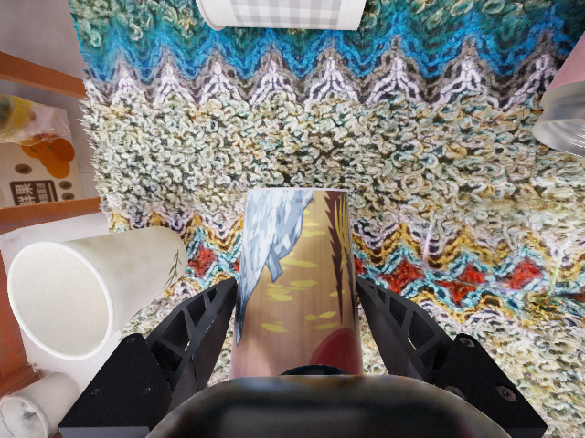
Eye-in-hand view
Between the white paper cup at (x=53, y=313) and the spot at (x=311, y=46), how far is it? They're about 9.9 inches apart.
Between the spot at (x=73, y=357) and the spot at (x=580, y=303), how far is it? They're about 12.6 inches apart.
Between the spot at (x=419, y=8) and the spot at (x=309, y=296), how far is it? They're about 7.3 inches apart.
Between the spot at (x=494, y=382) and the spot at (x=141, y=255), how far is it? They're about 7.6 inches apart.
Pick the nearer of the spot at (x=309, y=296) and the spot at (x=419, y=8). Looks like the spot at (x=309, y=296).
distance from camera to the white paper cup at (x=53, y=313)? Close to 6.7 inches.
